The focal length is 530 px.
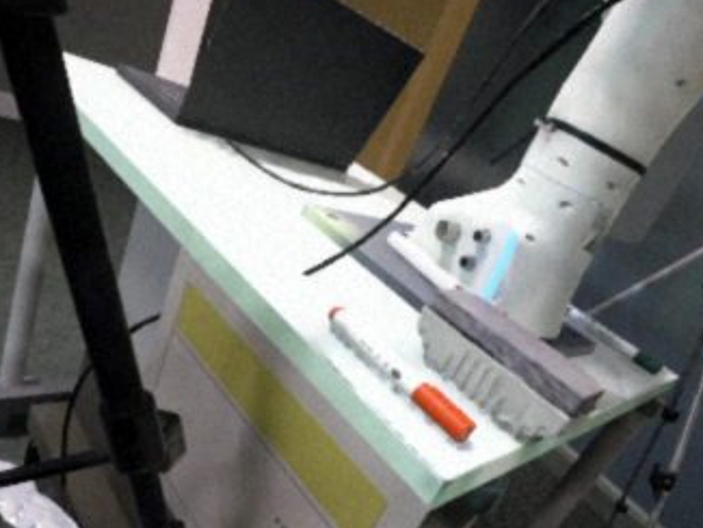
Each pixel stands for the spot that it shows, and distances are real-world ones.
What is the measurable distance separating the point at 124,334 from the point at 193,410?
186 millimetres

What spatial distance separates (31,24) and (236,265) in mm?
227

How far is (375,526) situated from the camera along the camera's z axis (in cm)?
30.3

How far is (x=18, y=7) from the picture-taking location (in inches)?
8.65

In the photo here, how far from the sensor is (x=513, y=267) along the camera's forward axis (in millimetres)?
508

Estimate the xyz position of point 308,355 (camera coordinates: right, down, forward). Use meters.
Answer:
(-0.028, 0.064, 0.360)

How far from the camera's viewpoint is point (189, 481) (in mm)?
445

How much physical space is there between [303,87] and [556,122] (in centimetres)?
43.1

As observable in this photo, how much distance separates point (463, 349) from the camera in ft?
1.249

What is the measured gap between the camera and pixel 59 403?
2.678ft

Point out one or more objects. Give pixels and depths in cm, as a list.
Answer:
- red marker (338, 317): 38.7 cm
- laptop (342, 83): 85.0 cm

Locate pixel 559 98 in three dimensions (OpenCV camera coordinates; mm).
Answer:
(201, -156, 515)

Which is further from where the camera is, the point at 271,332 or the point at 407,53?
the point at 407,53

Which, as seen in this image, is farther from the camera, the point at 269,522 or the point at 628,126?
the point at 628,126

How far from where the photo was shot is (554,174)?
19.63 inches

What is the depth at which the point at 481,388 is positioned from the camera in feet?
1.218

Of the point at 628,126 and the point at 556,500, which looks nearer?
the point at 628,126

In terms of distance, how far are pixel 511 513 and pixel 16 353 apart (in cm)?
127.2
